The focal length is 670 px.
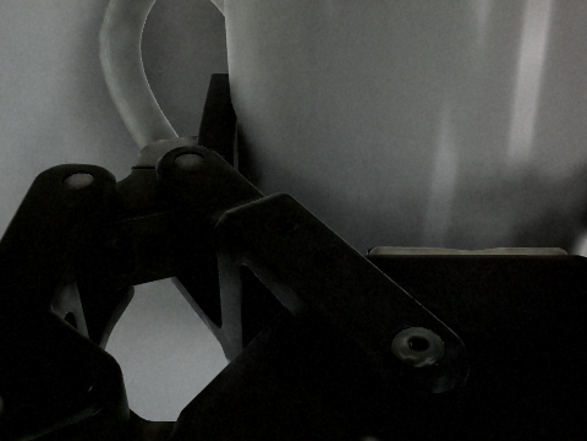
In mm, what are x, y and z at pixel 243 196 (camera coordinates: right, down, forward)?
(-8, -4, 108)

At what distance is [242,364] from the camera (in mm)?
83

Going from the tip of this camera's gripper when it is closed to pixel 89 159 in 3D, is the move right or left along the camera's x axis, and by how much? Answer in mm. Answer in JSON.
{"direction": "left", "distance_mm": 87}

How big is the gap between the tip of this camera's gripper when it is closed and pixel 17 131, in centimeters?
11.3

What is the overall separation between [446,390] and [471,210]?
1.89 inches

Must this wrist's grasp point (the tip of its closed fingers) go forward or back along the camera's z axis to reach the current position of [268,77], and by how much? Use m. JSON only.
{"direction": "back", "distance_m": 0.048}

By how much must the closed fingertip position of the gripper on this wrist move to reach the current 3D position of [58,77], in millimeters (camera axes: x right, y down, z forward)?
(-95, -11, 29)

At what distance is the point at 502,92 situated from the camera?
0.109m

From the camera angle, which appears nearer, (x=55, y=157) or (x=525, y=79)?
(x=525, y=79)

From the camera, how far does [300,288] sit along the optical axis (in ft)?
0.279

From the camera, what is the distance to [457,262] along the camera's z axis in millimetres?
99

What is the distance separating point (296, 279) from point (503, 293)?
0.029 m

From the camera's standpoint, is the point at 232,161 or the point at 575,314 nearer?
the point at 575,314

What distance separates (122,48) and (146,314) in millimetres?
82

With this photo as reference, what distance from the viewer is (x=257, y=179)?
5.17 inches

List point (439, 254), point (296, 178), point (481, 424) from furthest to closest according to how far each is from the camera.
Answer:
point (296, 178) → point (439, 254) → point (481, 424)

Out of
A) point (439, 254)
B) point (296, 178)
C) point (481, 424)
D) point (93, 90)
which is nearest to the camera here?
point (481, 424)

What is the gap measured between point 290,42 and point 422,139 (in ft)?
0.091

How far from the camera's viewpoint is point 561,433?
0.075 meters

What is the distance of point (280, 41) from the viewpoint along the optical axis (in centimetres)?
11.7

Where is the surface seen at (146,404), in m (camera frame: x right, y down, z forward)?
(-0.046, 0.058, 0.211)

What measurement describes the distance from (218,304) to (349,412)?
0.159ft

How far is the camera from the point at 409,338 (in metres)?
0.077

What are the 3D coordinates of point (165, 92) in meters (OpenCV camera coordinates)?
(-0.038, -0.038, 0.199)

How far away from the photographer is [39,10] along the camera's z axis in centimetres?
19.6

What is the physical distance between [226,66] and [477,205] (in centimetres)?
10.7

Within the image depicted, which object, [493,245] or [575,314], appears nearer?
[575,314]
